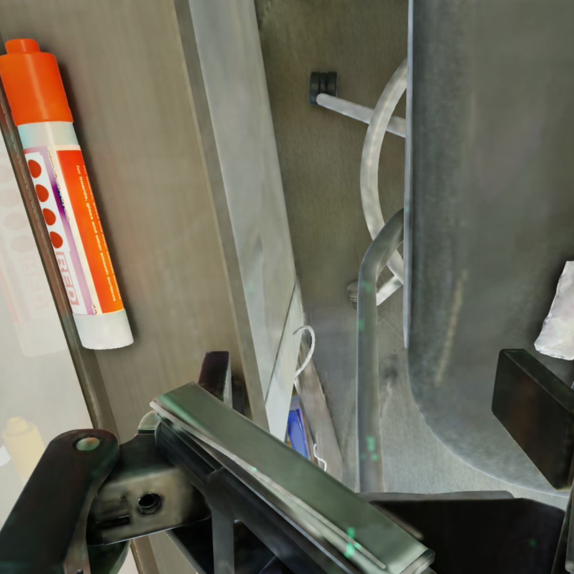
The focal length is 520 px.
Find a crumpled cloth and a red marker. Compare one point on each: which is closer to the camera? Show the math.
Crumpled cloth: at (564, 328), depth ≈ 34.0 cm
Red marker: at (75, 257), depth ≈ 21.9 cm
Compare the depths: 21.9 < 34.0
Closer to the camera: red marker
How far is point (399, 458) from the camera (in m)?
1.28
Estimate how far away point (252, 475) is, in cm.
8.4
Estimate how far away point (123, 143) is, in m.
0.22
